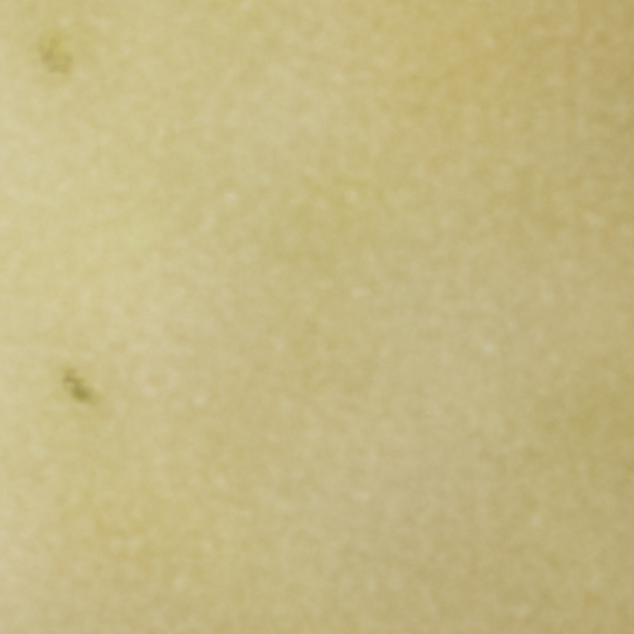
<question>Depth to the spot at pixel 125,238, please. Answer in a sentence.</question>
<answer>It's about 7.7 centimeters away.</answer>
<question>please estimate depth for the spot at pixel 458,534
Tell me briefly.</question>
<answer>7.8 centimeters from the camera.</answer>
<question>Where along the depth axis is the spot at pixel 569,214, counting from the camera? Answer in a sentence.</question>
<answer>I'd estimate 7.8 centimeters.</answer>
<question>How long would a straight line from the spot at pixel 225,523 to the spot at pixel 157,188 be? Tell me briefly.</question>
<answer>Looks like 1.7 centimeters.</answer>
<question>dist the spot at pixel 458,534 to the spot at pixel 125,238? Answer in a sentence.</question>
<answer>That's roughly 2.2 centimeters.</answer>
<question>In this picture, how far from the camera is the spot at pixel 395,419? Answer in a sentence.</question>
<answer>The spot at pixel 395,419 sits about 7.8 centimeters away.</answer>
